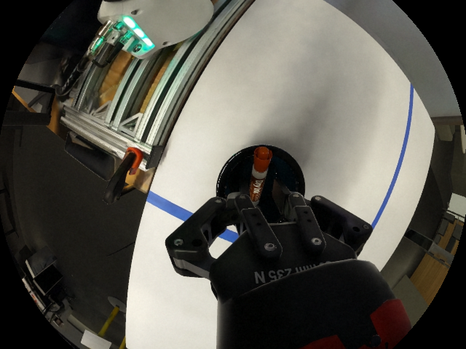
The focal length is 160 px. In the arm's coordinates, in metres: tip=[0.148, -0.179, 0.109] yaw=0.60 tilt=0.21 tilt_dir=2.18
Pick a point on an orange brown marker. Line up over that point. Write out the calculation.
Orange brown marker: at (255, 179)
Where the gripper would land: (257, 183)
Error right in the image ≈ -0.002 m
Error up in the image ≈ 0.005 m
Image right, in the arm's axes = (cos(yaw), sin(yaw)) = (cos(0.60), sin(0.60)) = (0.825, 0.565)
Image up, in the arm's axes = (-sin(yaw), cos(yaw)) = (-0.565, 0.825)
Move = error right × image right + error up × image up = -0.002 × (0.825, 0.565) + 0.005 × (-0.565, 0.825) = (-0.004, 0.003) m
New position = tip + move = (0.148, -0.179) + (-0.004, 0.003) = (0.144, -0.176) m
Distance to move = √((-0.004)² + 0.003²) = 0.005 m
Already lined up (within 0.02 m)? 0.005 < 0.02, so yes
